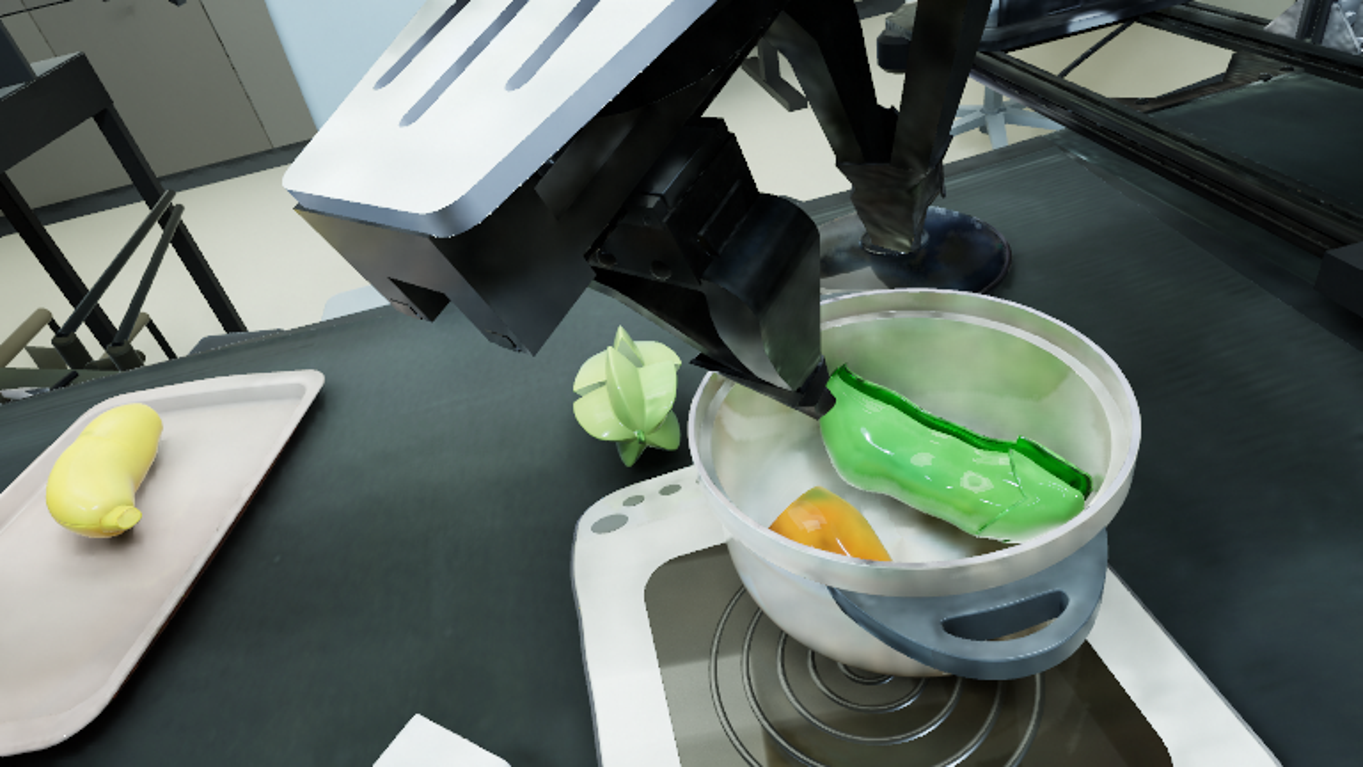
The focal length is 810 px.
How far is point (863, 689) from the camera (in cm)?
21.8
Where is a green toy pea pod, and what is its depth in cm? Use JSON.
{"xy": [900, 469], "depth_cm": 24.6}
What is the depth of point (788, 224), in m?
0.125
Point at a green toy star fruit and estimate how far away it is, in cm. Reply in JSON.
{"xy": [634, 418], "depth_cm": 33.0}
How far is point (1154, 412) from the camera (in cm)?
32.5
